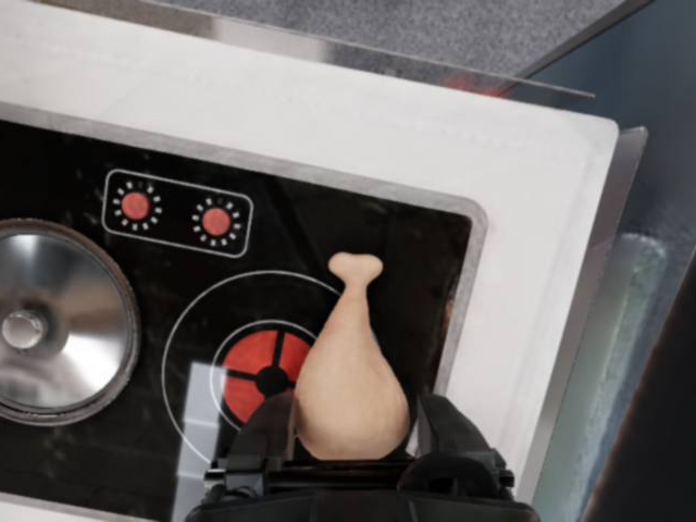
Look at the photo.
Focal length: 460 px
Under 370 mm from the camera, the silver pot lid located at column 33, row 324? yes
How distant is the silver pot lid located at column 33, row 324 from the toy chicken drumstick located at column 328, row 388 in mm? Use a full sentence. distance from the toy chicken drumstick located at column 328, row 388 to the silver pot lid located at column 33, row 324 is roughly 136 mm
Find the depth of the spot at column 238, row 482. I need it in mm. Use a full sentence. From where the picture was taken, the spot at column 238, row 482 is about 142 mm away.
What's the as-the-crow-flies distance from the spot at column 586, row 179 to the spot at column 238, row 482 in mm? Use a full sentence. In the real scene, the spot at column 586, row 179 and the spot at column 238, row 482 are separated by 191 mm, point to point.
Let me check the distance from the spot at column 119, row 519 to the spot at column 36, row 336. I need it in mm. Use a full sentence. The real-world distance between the spot at column 119, row 519 and the spot at column 36, row 336 is approximately 104 mm.
What's the range from the camera to the toy chicken drumstick located at column 328, row 388 in mm? Use a full sentence. The estimated depth of the toy chicken drumstick located at column 328, row 388 from the camera is 181 mm.
What's the depth of the spot at column 586, row 179 in this frame in mm? Use a full sentence. Along the camera's viewing axis, the spot at column 586, row 179 is 211 mm out.
Estimate, in the real 3D scene, the distance from the spot at column 126, row 272 to the spot at column 485, row 188. I need it in mm. Reply in plain English. Straight-line distance, the spot at column 126, row 272 to the spot at column 485, row 188: 171 mm.
